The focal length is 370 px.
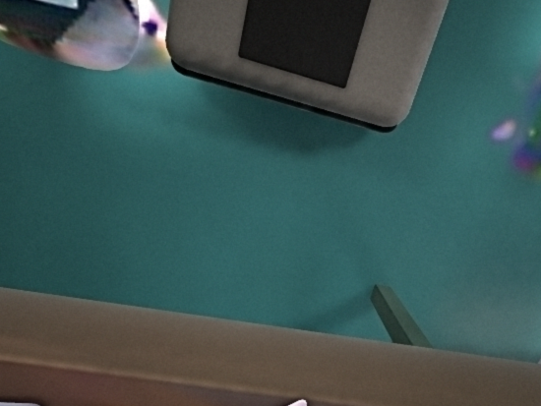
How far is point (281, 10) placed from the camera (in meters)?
0.713

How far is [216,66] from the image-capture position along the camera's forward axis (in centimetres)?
74.5

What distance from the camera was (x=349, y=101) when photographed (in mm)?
740

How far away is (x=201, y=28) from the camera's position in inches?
28.69

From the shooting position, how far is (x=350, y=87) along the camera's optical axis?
73.2 cm

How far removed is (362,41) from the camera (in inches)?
28.37

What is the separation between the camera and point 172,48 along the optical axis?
0.744 metres

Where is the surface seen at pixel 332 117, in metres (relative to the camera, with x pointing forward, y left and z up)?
(0.841, -0.142, 0.151)

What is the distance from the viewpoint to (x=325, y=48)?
0.718 meters

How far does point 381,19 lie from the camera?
715 millimetres
